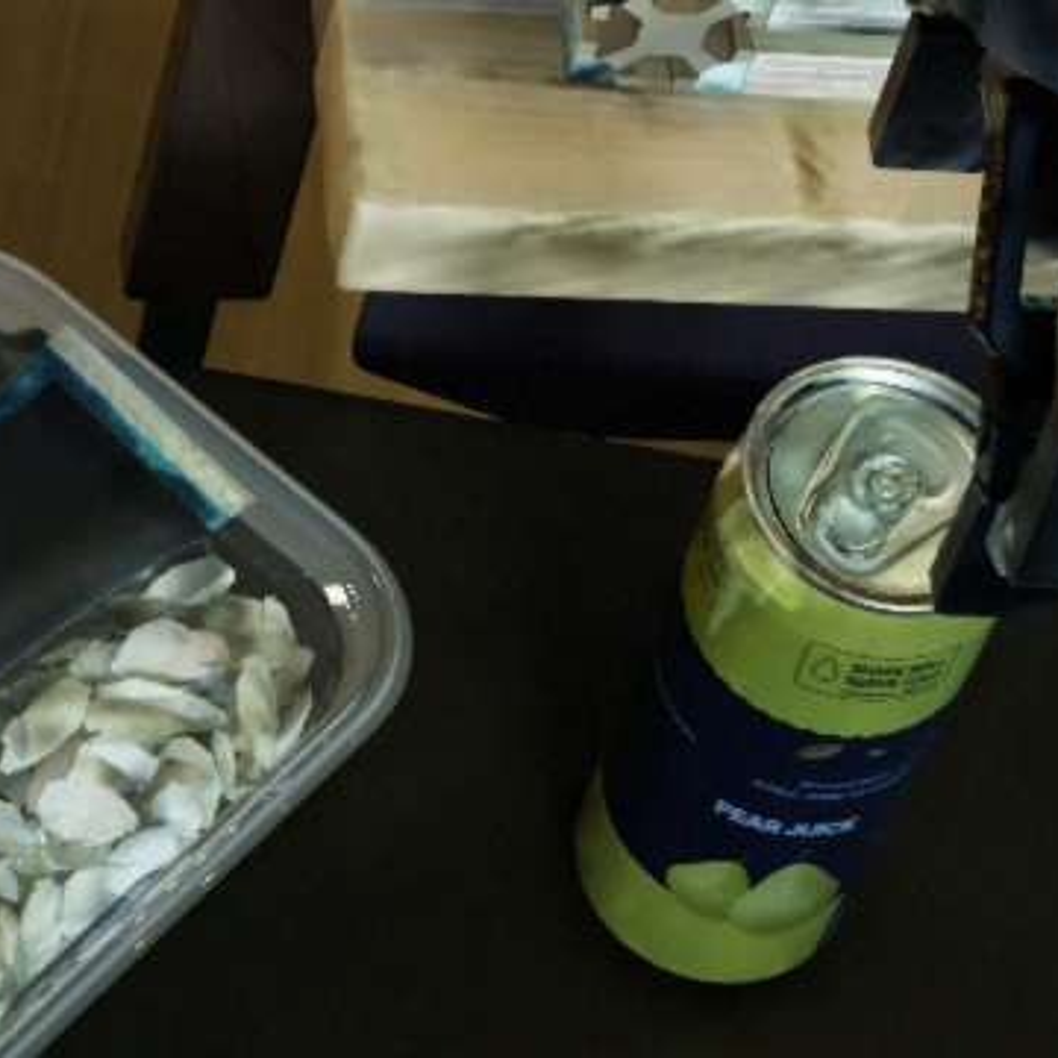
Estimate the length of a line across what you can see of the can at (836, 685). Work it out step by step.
True size ≈ 5.6 cm
Endpoints: (661, 612), (940, 729)
Size in pixels = √((940 − 661)² + (729 − 612)²) = 303 px
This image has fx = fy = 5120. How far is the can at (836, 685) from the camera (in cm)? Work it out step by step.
Distance from the camera = focal length × true size ÷ size in pixels = 5120 × 5.6 ÷ 303 = 94.6 cm
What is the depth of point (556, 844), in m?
1.033
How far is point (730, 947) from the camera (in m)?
1.004
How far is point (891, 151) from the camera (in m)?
0.895
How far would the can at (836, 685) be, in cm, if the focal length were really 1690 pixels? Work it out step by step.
Distance from the camera = focal length × true size ÷ size in pixels = 1690 × 5.6 ÷ 303 = 31.2 cm
